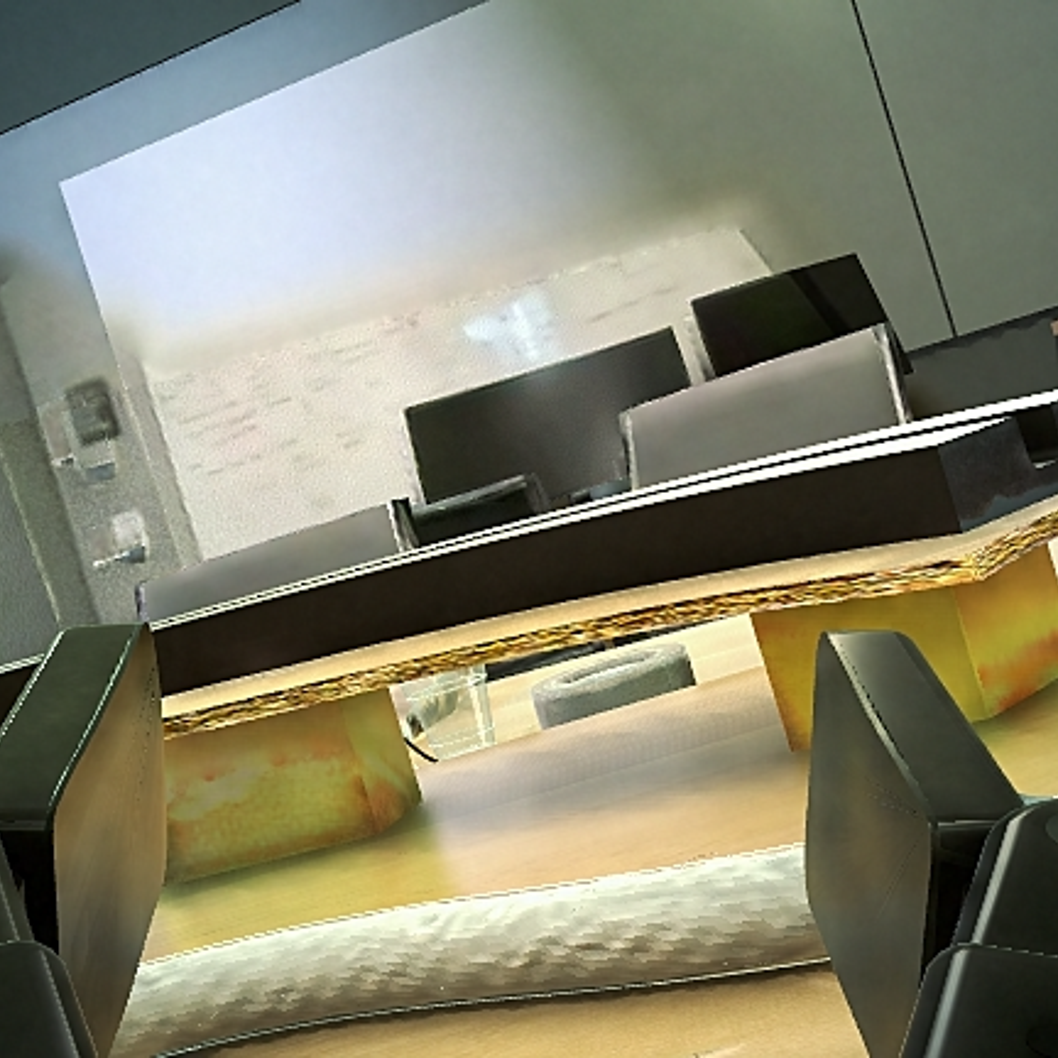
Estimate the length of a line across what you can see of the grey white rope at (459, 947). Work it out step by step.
Actual size ≈ 1.8 cm
Edge pixels: (452, 899), (468, 1003)
Size in the image = √((468 - 452)² + (1003 - 899)²) = 105 px
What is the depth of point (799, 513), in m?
0.44
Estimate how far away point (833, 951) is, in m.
0.14
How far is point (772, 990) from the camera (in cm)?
29.3
